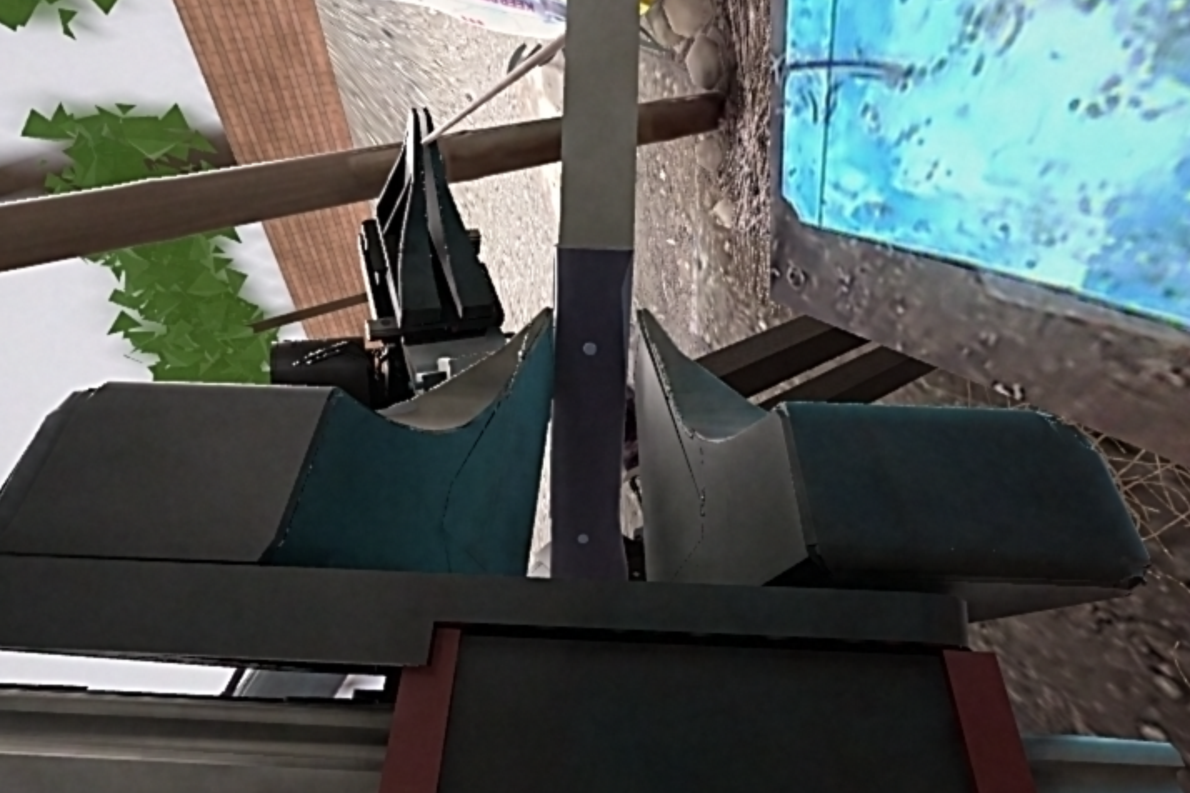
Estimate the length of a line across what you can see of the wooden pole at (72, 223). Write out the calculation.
Real span ~ 6.7 cm
Opposite edges: (67, 193), (78, 256)
Span in pixels = sqrt((78 - 67)**2 + (256 - 193)**2) = 64 px
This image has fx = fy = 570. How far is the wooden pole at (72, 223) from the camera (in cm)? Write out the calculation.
Distance from the camera = focal length * real span / span in pixels = 570 * 6.7 / 64 = 59.7 cm
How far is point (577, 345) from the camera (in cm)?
14.3
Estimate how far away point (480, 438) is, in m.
0.077
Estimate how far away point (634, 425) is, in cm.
62.9
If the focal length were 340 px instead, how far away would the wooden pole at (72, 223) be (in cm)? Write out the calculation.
Distance from the camera = focal length * real span / span in pixels = 340 * 6.7 / 64 = 35.6 cm
